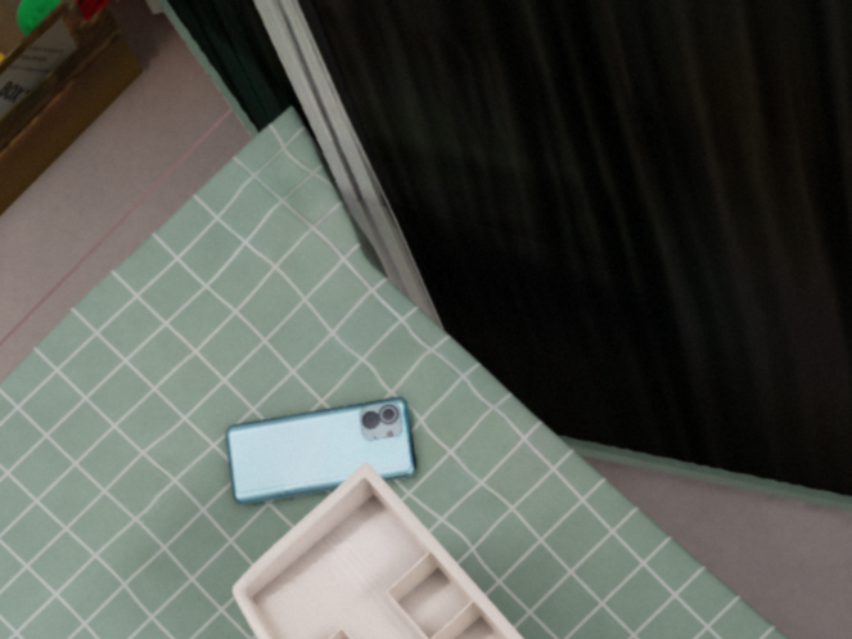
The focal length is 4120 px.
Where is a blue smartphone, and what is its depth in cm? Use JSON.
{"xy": [293, 449], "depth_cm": 361.3}
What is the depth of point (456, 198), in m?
3.628
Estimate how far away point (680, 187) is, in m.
3.425
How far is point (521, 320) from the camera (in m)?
3.936
